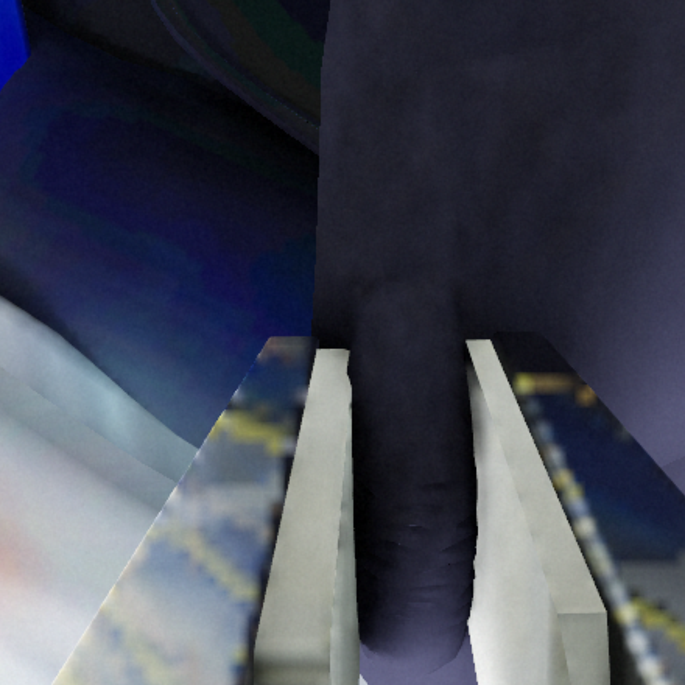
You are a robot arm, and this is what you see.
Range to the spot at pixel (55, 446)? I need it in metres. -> Roughly 0.241 metres from the viewpoint.
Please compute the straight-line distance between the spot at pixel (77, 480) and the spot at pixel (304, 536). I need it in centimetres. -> Around 20.9 centimetres, point to point.
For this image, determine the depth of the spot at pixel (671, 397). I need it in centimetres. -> Looks like 9.9 centimetres.
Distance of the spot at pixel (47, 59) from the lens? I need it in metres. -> 0.327 metres or so.
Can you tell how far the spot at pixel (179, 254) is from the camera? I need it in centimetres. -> Approximately 28.9 centimetres.
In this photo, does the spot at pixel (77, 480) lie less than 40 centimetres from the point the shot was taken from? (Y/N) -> Y
